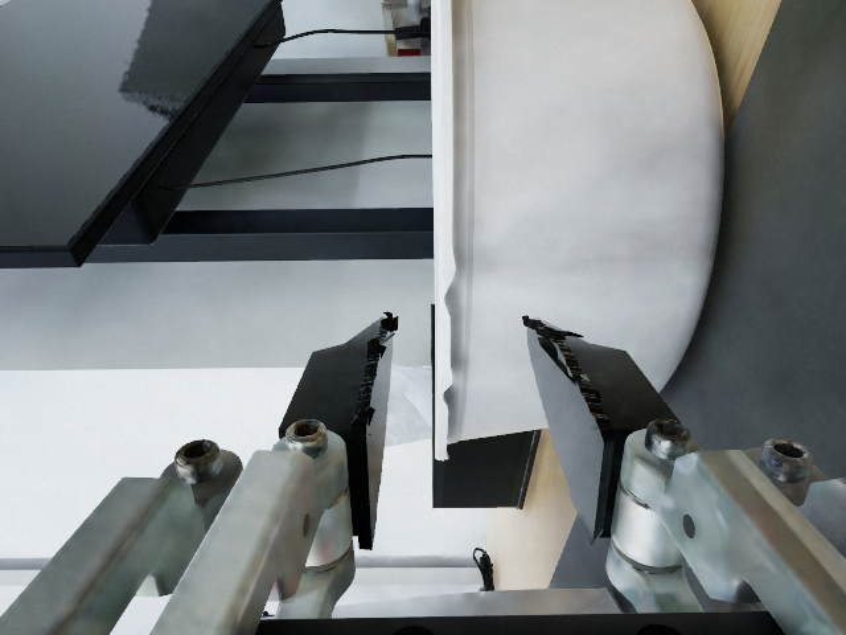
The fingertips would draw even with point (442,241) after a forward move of 2.2cm.
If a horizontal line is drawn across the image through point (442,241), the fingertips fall below it.
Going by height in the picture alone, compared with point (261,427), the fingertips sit higher.
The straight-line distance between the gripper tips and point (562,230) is 5.0cm.
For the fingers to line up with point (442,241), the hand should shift 0.4cm to the left.
